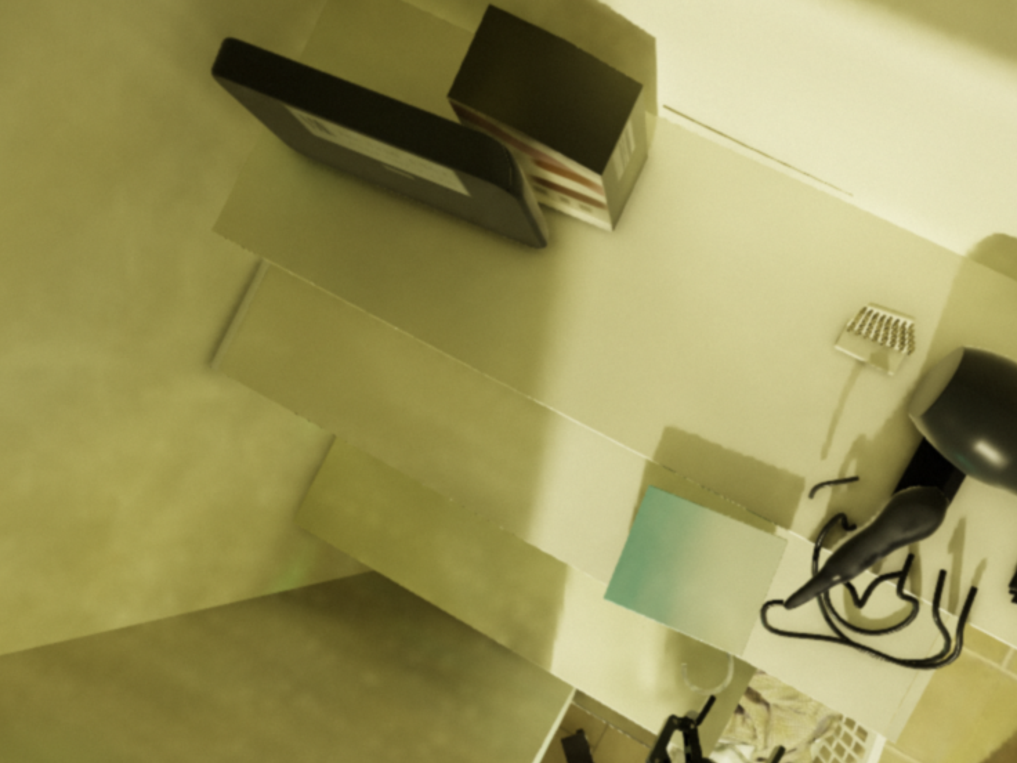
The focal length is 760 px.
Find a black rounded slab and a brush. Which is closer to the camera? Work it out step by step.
Black rounded slab: pixel (449, 177), depth ≈ 60.0 cm
Brush: pixel (867, 340), depth ≈ 66.7 cm
Depths: 60.0 < 66.7
Closer to the camera: black rounded slab
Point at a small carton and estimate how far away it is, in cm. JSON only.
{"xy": [581, 166], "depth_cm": 58.1}
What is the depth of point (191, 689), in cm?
90.8
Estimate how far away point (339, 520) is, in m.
1.23
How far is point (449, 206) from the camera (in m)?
0.69
